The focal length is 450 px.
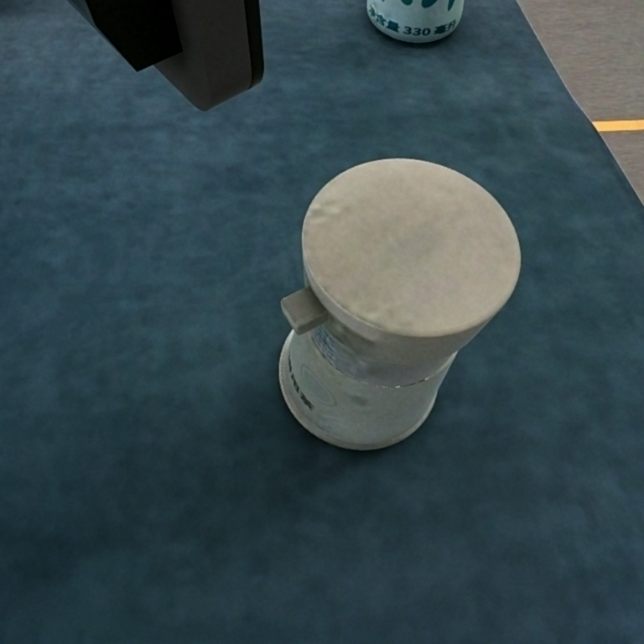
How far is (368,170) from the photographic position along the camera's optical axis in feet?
0.397

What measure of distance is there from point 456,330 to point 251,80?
0.232 feet

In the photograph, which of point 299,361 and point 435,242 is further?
point 299,361

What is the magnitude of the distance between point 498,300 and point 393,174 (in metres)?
0.044

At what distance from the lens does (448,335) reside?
10.1 cm

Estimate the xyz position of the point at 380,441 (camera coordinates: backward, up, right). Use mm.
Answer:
(-191, -51, 25)

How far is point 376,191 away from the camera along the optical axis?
118 millimetres

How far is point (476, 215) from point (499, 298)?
0.080 ft

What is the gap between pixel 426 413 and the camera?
0.199m

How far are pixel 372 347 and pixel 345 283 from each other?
0.018m

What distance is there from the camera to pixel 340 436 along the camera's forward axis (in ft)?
0.615

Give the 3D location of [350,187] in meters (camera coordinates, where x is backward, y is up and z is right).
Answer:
(-0.118, 0.035, 0.007)

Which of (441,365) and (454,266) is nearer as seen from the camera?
(454,266)

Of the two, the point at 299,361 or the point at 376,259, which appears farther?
the point at 299,361

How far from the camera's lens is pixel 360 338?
4.28 inches

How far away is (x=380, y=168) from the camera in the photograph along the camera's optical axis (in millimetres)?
122

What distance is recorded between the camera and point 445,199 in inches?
4.63

